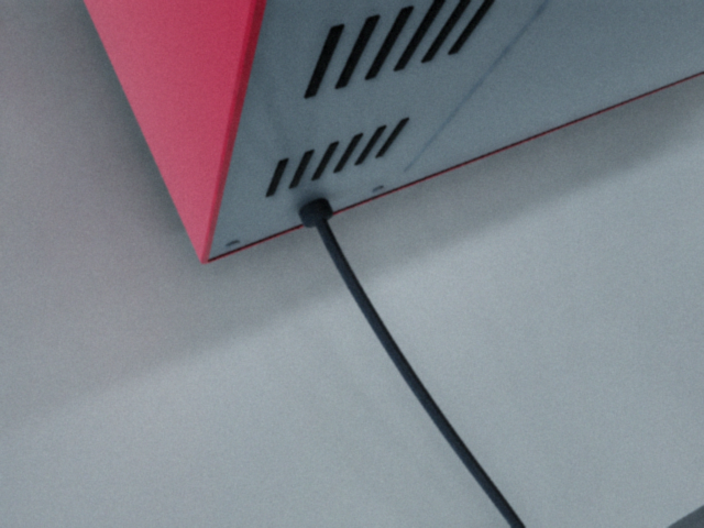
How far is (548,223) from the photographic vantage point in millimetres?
326

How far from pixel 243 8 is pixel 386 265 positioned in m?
0.196

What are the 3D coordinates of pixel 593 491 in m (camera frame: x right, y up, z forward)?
(0.108, -0.102, 0.293)

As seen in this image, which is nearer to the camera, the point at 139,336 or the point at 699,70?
the point at 139,336

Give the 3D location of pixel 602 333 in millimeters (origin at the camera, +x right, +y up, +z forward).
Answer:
(121, -34, 317)

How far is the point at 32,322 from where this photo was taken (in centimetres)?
25.0

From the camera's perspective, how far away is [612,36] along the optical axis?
0.208 metres

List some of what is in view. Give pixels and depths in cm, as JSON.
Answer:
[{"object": "black oven power cord", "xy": [490, 484], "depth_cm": 23.7}]

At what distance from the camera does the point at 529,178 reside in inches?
13.02

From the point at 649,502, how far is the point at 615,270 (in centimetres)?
11.0

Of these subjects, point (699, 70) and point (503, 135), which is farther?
point (699, 70)

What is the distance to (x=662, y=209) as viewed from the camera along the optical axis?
348 millimetres

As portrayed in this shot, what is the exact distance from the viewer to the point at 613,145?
351 mm

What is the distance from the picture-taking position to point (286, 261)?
0.931 feet

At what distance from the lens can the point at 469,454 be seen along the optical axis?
9.24 inches

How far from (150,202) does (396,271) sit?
11.1cm

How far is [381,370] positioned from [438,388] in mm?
27

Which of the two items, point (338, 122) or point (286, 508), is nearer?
point (338, 122)
